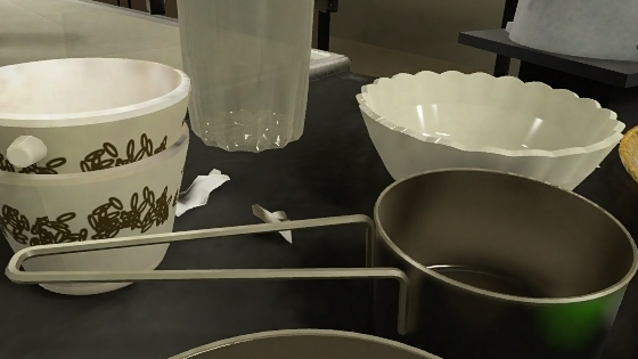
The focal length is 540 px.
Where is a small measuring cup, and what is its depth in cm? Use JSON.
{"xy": [473, 247], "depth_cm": 19.8}
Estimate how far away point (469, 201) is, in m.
0.191
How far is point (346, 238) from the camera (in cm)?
21.5
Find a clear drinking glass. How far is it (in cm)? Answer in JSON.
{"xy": [264, 79], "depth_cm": 27.0}
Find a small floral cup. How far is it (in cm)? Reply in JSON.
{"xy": [38, 96], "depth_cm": 18.8}
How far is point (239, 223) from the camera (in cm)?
22.2
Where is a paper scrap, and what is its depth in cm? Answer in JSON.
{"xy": [190, 197], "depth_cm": 23.5}
